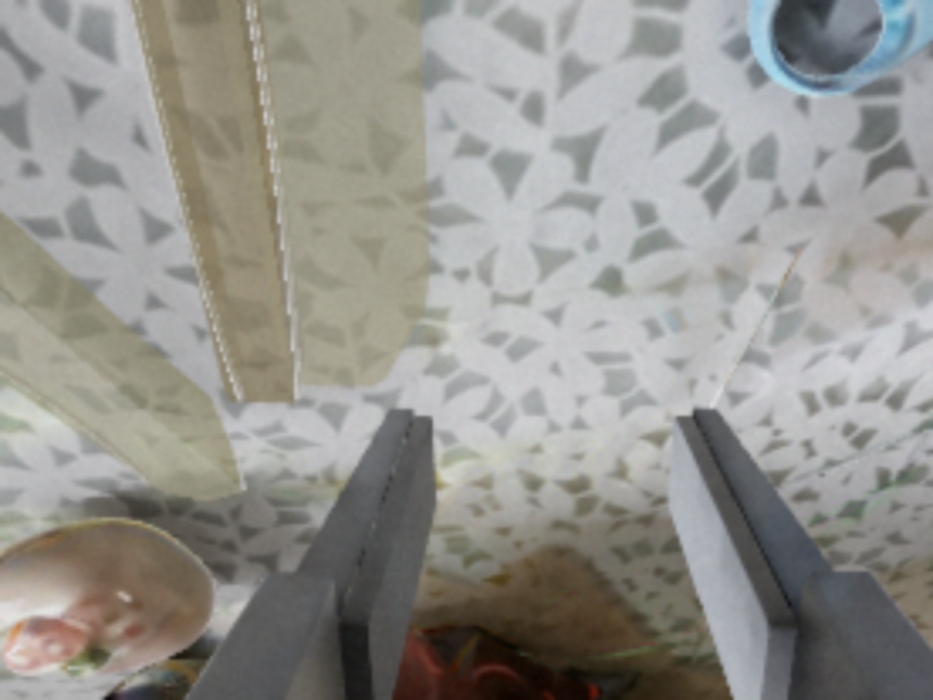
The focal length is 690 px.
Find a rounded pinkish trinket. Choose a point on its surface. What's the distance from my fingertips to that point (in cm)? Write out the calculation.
Where the fingertips would meet: at (553, 461), depth ≈ 11.8 cm
Rounded pinkish trinket: at (113, 586), depth ≈ 17.5 cm
Ahead = object depth - fingertip depth = 17.5 - 11.8 = 5.7 cm
Right of the fingertips ≈ -11.0 cm
Down from the fingertips ≈ 4.5 cm
Distance = √(ahead² + right² + down²) = √(5.7² + (-11.0)² + 4.5²) = 13.2 cm
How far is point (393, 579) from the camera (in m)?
0.083
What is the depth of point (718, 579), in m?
0.088
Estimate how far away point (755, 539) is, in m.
0.083
